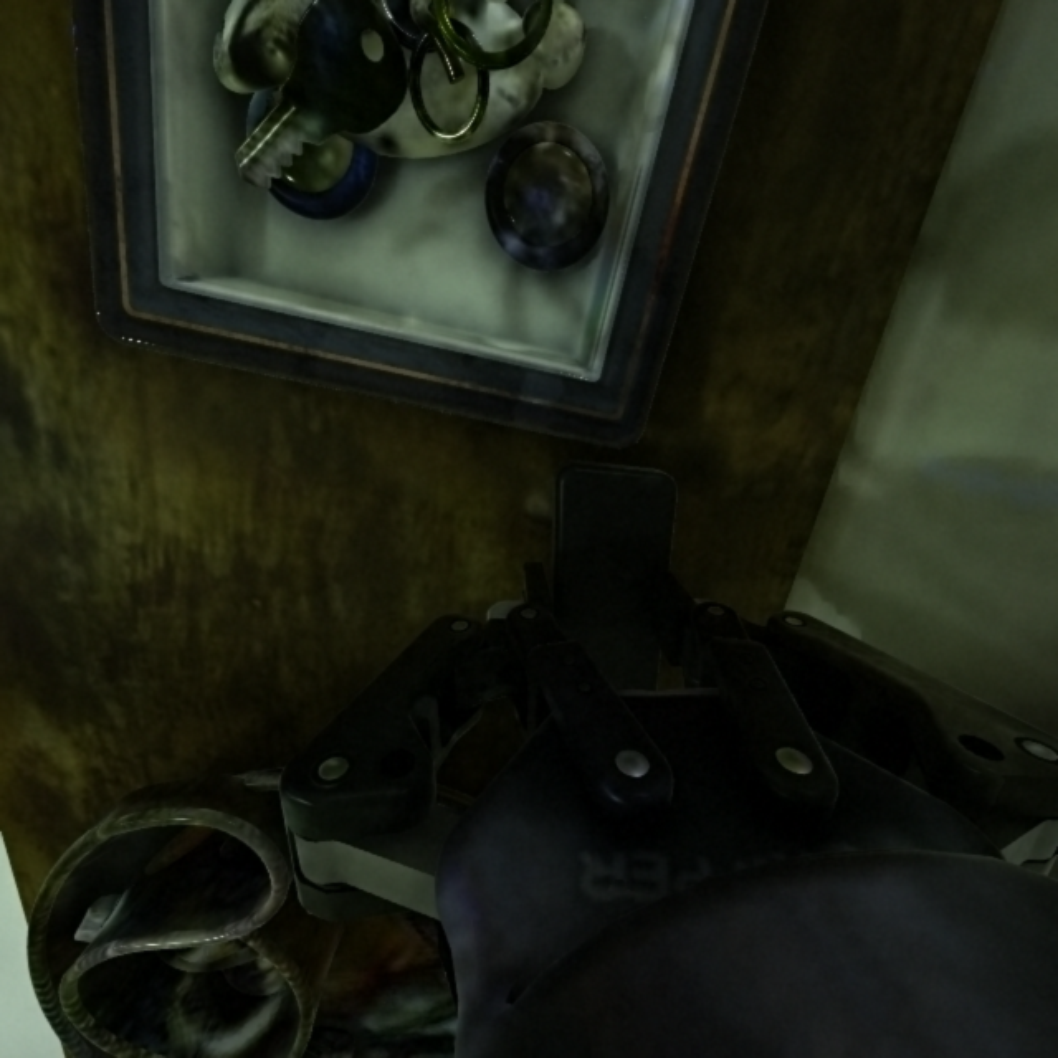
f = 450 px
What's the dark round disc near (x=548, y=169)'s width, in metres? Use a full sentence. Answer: Edge to edge, the dark round disc near (x=548, y=169) spans 0.037 meters.
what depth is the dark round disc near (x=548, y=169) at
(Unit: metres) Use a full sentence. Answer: Measured from the camera, the dark round disc near (x=548, y=169) is 0.129 meters away.
